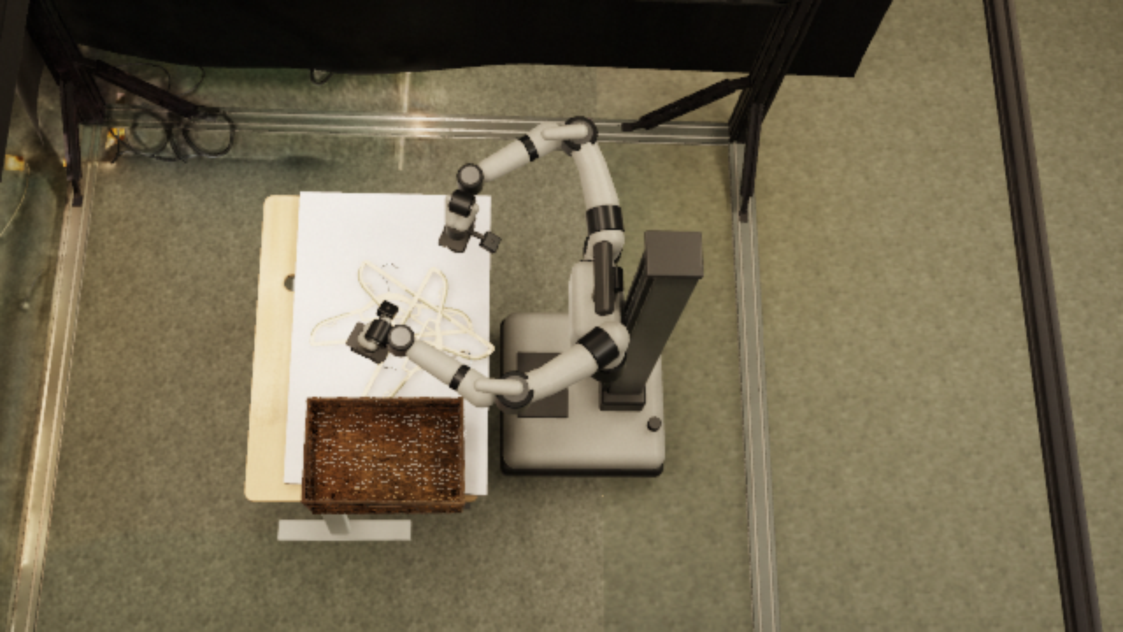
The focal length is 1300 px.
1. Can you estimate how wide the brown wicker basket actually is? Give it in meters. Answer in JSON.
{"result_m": 0.39}
